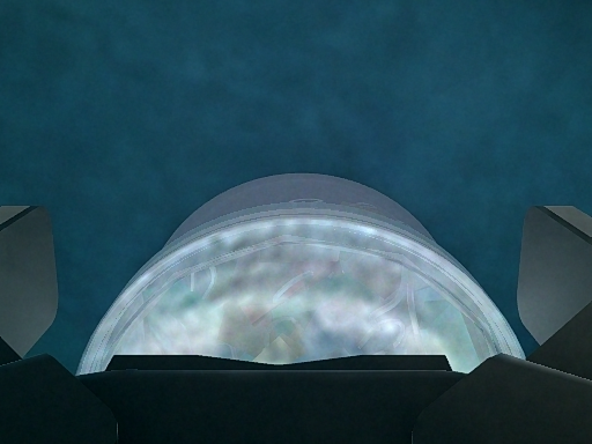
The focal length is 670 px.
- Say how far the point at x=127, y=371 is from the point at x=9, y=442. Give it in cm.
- Straight line: 2.5 cm.
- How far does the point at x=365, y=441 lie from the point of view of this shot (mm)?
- Maybe 47 mm.
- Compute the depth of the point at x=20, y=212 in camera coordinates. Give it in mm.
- Close to 111 mm.
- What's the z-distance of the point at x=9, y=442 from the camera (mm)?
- The point at x=9, y=442 sits about 32 mm away.
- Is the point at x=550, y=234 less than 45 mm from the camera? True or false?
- False.
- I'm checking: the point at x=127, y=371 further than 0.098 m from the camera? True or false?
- False.
